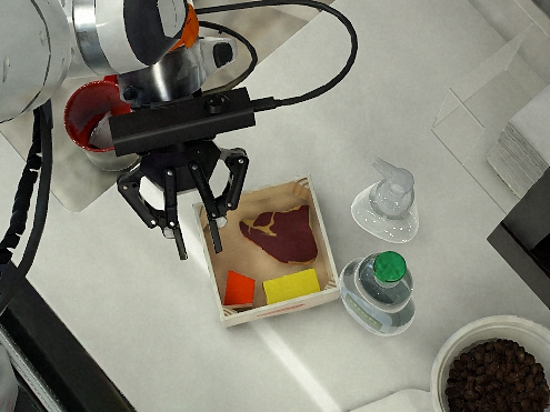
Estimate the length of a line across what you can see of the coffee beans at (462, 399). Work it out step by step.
Actual size ≈ 3.5 cm
Endpoints: (449, 406), (478, 393)
Size in the image = √((478 − 449)² + (406 − 393)²) = 32 px
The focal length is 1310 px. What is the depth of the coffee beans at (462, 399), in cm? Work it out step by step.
Depth = focal length × actual size / size in the image = 1310 × 3.5 / 32 = 143.3 cm
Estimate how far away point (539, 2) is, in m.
1.373
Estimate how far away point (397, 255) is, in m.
1.224
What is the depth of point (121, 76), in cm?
125.0
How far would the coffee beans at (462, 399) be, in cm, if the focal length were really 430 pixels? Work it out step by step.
Depth = focal length × actual size / size in the image = 430 × 3.5 / 32 = 47.0 cm
